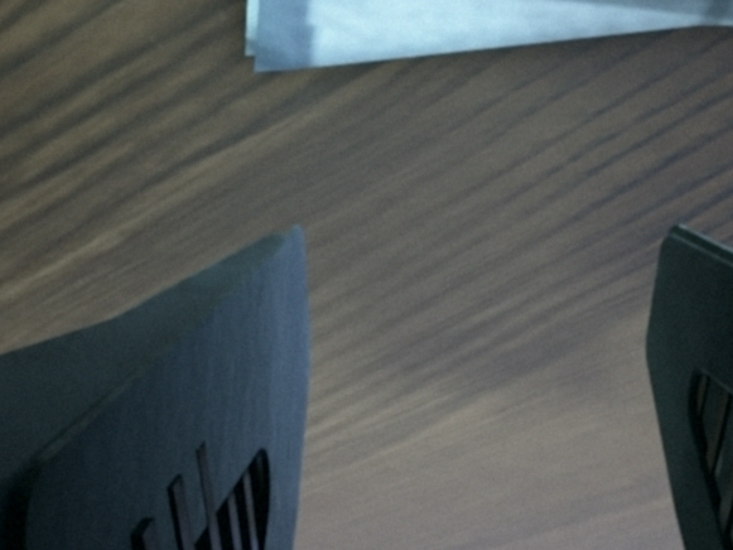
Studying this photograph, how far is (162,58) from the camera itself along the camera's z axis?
164mm

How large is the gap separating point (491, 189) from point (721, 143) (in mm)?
49

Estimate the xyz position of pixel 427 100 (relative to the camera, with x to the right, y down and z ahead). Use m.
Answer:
(0.012, -0.034, 0.175)

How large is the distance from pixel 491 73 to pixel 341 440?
145 mm

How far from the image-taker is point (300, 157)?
0.18m

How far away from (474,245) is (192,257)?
0.07 meters

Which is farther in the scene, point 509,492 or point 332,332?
point 509,492

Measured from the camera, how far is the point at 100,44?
0.530 feet

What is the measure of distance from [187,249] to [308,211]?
3.0 cm

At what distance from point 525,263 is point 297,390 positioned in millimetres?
139

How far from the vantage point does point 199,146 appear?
18.2cm

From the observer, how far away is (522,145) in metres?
0.19

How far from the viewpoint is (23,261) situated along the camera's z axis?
0.21 metres

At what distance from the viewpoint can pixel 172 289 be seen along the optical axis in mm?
61

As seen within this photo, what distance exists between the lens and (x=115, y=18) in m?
0.16

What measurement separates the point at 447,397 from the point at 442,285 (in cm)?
5.4

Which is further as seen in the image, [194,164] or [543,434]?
[543,434]

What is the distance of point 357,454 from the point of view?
28.9 centimetres

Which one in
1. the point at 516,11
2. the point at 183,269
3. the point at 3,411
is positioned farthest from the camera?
the point at 183,269

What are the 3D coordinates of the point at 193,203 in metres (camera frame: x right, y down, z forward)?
(-0.037, -0.015, 0.195)

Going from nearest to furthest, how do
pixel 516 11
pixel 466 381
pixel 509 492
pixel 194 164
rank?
pixel 516 11, pixel 194 164, pixel 466 381, pixel 509 492

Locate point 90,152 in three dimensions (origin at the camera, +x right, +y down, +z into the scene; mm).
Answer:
(-54, -24, 182)
